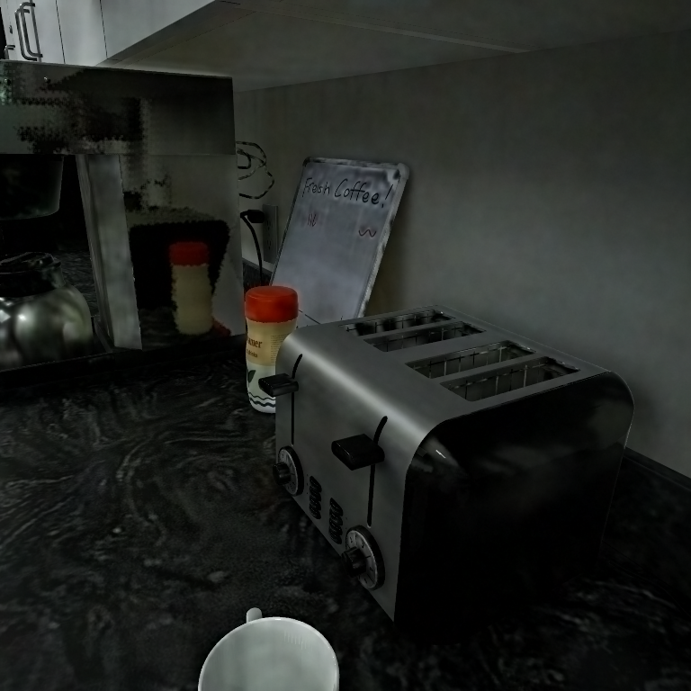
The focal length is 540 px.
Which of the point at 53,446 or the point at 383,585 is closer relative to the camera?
the point at 383,585

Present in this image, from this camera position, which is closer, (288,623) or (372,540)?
(288,623)

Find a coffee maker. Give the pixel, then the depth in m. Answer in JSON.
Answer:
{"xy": [170, 178], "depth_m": 0.799}

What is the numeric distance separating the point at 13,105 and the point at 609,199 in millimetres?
701

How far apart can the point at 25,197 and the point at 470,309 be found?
2.050 feet

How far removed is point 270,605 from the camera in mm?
455

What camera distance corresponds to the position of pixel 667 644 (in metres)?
0.430

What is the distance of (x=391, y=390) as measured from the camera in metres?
0.422

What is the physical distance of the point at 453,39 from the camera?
0.486 m

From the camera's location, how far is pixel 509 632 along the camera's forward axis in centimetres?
43.7

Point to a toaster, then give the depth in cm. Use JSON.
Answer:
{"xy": [488, 474], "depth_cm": 37.1}

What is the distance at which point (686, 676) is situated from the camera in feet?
1.329

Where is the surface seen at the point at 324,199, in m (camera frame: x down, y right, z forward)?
(-0.234, -0.034, 0.859)

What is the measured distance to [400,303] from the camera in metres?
0.786

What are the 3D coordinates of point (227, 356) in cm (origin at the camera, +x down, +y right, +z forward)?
(2.0, -20.7, 94.1)

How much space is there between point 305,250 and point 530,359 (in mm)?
487

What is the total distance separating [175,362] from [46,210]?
0.964ft

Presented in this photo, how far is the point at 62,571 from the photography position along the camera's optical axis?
0.482m

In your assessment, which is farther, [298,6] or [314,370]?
[314,370]
